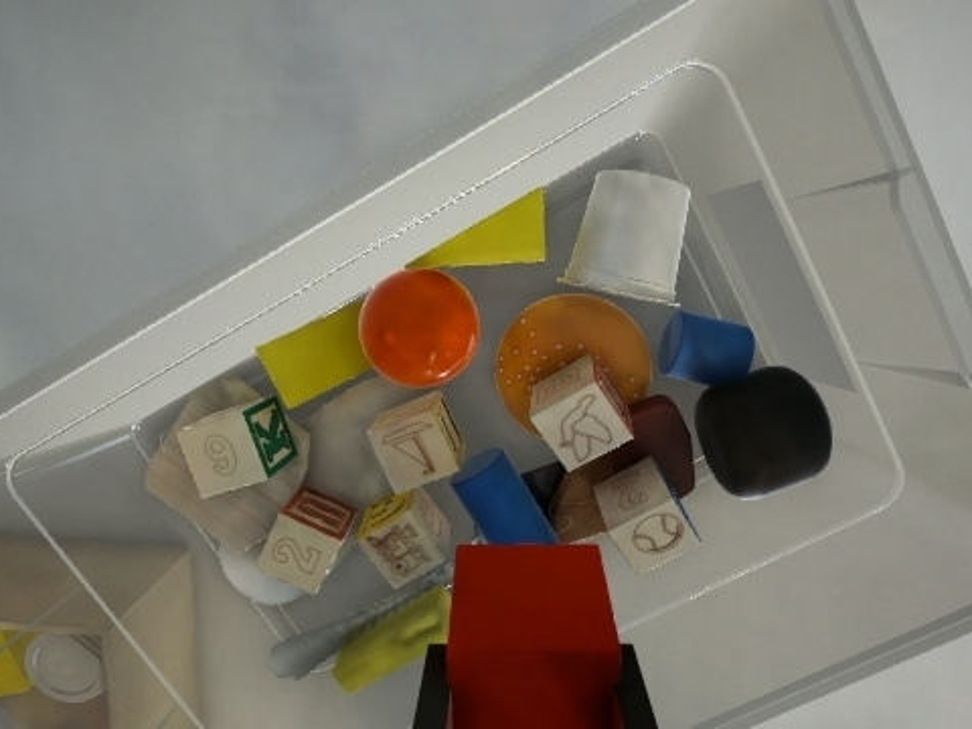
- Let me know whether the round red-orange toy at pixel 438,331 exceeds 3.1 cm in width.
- yes
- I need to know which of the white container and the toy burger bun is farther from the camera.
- the toy burger bun
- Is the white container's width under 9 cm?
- yes
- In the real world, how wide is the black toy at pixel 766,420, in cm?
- ~5.3 cm
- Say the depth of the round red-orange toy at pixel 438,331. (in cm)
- ~21.7 cm
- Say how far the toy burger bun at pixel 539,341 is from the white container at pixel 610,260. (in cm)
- ~5.1 cm
